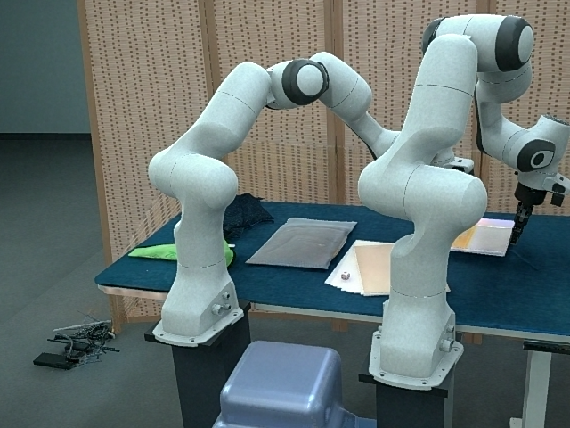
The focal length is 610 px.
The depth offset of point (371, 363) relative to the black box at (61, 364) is -4.6 ft.
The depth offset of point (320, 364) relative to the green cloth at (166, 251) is -1.9 ft.
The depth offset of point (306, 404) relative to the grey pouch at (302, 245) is -2.1 ft.
